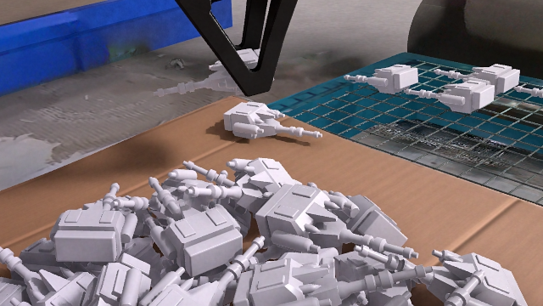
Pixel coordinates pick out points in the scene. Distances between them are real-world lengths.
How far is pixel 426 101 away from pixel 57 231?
386 millimetres

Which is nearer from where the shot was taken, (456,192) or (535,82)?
(456,192)

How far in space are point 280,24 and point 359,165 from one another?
105 mm

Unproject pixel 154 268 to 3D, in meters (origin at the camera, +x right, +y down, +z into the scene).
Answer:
(-0.051, 0.050, 0.275)

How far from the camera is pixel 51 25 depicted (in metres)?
0.74

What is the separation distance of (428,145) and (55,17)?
0.47 meters

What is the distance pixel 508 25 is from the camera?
546 mm

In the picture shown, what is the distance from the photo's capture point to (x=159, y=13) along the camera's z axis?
855 millimetres

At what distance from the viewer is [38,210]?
0.35m

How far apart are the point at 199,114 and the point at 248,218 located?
17.8 centimetres

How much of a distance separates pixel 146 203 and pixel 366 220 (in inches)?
3.89

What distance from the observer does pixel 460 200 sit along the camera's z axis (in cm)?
33.4

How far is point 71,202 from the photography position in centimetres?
35.8

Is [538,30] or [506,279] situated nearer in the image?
[506,279]

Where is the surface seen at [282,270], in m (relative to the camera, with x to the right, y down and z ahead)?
(0.004, 0.041, 0.220)

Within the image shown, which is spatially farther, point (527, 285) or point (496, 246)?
point (496, 246)

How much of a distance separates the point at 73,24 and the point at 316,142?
466mm

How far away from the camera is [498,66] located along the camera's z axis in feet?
1.58

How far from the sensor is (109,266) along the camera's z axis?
229mm

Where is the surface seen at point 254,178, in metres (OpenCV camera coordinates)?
(-0.008, 0.011, 0.278)

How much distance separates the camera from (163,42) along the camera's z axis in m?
0.87

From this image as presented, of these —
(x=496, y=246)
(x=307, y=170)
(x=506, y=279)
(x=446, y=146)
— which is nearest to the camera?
(x=506, y=279)

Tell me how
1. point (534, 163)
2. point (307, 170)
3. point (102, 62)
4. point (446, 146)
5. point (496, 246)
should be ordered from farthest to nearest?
point (102, 62), point (446, 146), point (534, 163), point (307, 170), point (496, 246)
